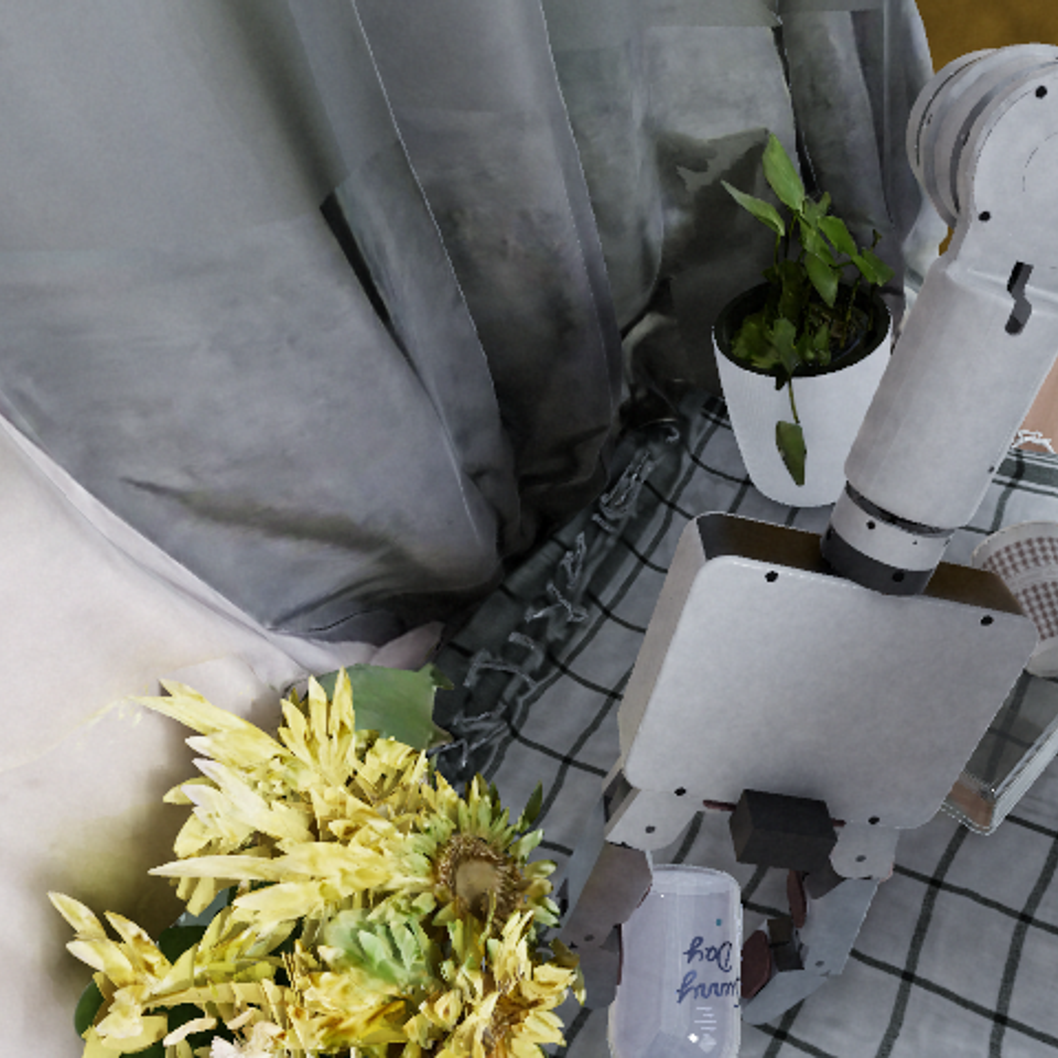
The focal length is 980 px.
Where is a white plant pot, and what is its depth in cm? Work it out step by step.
Location: (801, 408)
Opposite edges: (792, 504), (809, 198)
Apparent size = √((809 − 792)² + (504 − 198)²) = 306 px
True size ≈ 25.3 cm
Depth = focal length × true size ÷ apparent size = 980 × 25.3 ÷ 306 = 81.0 cm
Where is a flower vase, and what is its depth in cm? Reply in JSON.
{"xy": [322, 884], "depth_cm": 39.7}
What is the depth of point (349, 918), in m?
0.394
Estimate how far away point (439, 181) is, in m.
0.613
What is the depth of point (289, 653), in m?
0.644
